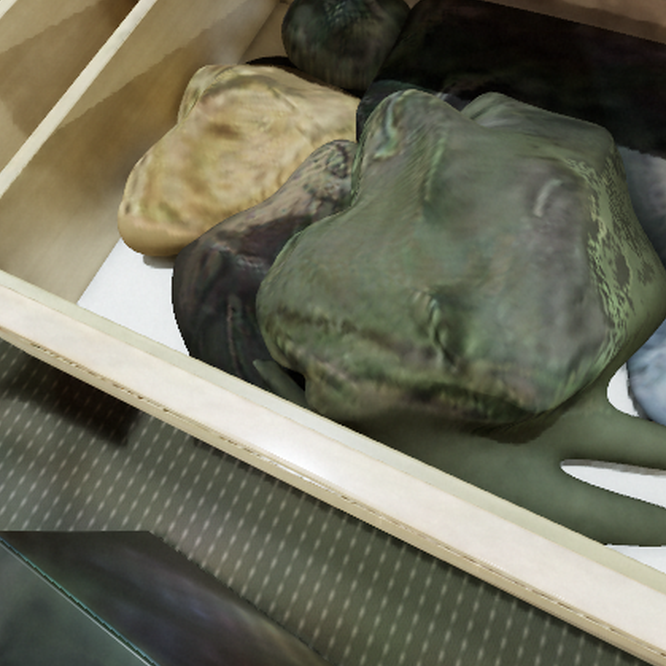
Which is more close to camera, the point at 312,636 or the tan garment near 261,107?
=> tan garment near 261,107
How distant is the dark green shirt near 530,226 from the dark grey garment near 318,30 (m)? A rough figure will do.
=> 0.31
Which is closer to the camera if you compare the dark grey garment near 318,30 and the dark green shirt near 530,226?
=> dark green shirt
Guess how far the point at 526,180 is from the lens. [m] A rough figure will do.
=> 0.28
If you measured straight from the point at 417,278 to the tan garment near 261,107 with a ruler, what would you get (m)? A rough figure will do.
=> 0.25
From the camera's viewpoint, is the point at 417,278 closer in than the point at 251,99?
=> yes
